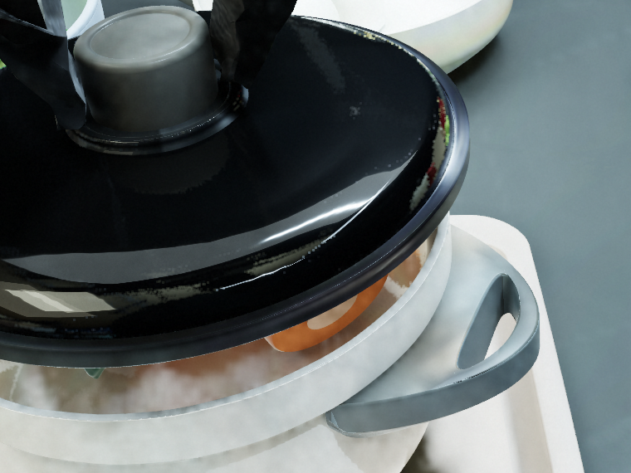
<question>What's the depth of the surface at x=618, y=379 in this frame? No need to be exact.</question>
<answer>About 0.28 metres.</answer>
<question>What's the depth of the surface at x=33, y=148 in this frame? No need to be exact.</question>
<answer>About 0.22 metres.</answer>
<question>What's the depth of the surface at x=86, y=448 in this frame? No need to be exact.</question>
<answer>About 0.20 metres.</answer>
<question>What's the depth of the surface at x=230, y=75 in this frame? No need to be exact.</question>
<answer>About 0.21 metres.</answer>
